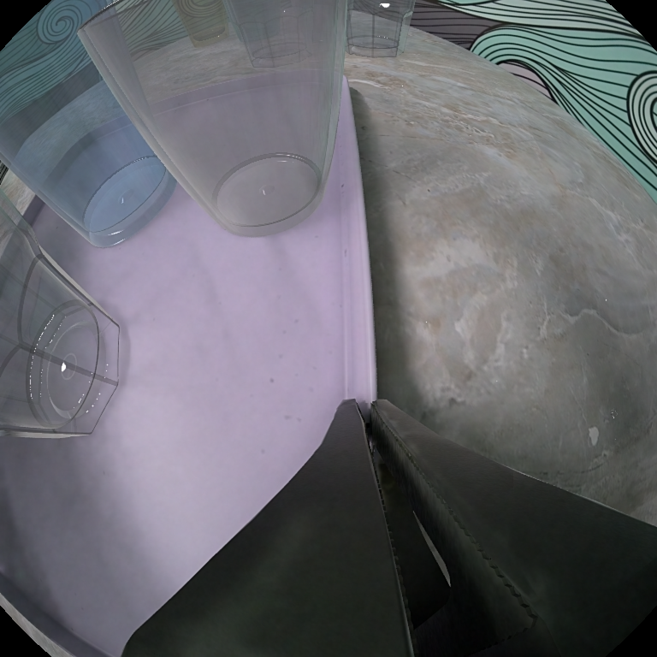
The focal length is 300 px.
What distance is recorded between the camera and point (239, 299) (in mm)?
104

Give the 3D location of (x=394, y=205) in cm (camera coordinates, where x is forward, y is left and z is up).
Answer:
(12.9, -3.1, 5.8)

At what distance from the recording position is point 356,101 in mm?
166

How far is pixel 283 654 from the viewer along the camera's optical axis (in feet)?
0.03

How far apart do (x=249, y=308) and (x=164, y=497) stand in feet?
0.24

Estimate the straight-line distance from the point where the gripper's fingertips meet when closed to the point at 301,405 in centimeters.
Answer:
2.0

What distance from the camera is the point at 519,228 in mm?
122

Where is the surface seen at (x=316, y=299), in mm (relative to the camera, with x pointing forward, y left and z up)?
(102, 4, 10)

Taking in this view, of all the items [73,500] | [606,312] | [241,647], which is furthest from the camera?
[606,312]

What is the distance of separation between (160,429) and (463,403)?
0.11m

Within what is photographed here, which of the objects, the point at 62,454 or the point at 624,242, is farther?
the point at 624,242

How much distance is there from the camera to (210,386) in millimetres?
93

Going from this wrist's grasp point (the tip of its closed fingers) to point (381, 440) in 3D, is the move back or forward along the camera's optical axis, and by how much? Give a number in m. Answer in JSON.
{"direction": "back", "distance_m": 0.022}

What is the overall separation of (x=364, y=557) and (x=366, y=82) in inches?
10.64

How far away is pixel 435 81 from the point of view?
18.0 cm

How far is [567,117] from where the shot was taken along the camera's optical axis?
17.1 centimetres

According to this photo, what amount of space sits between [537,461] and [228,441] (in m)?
0.11

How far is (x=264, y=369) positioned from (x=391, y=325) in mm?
49

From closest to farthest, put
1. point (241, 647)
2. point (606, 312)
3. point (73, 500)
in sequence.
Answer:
point (241, 647) < point (73, 500) < point (606, 312)

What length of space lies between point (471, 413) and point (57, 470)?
0.17m

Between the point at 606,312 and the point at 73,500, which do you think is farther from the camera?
the point at 606,312

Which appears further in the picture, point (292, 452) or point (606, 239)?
point (606, 239)

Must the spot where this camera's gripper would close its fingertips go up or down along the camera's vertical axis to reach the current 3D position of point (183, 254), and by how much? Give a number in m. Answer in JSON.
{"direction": "up", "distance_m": 0.057}

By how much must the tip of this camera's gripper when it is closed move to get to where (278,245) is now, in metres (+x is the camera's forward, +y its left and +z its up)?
(0.031, 0.029, 0.058)

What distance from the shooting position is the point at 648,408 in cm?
8.5

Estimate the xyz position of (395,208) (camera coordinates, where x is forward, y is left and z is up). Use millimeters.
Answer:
(128, -31, 56)

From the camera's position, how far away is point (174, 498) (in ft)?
0.26
